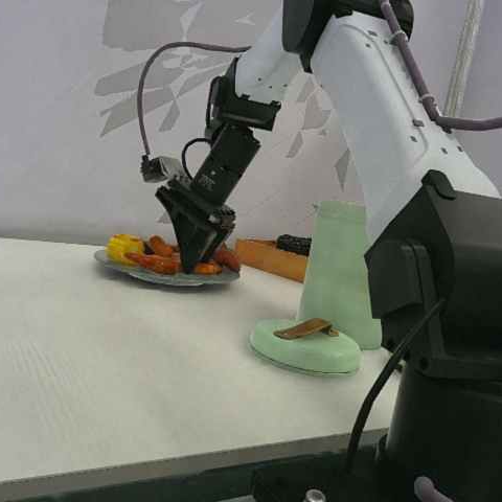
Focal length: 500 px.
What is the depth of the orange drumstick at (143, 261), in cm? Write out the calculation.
Physical span: about 7.2 cm
Edges: (125, 258), (177, 268)
Span in pixels = sqrt((177 - 125)^2 + (268 - 258)^2) = 53 px
Distance = focal length * physical span / span in pixels = 500 * 7.2 / 53 = 67.9 cm
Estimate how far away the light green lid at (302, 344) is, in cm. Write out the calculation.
Physical span: about 10.5 cm
Edges: (251, 337), (360, 353)
Span in pixels = sqrt((360 - 251)^2 + (353 - 337)^2) = 110 px
Distance = focal length * physical span / span in pixels = 500 * 10.5 / 110 = 47.7 cm
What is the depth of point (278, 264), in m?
0.945
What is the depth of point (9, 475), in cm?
24.7
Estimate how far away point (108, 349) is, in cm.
43.4
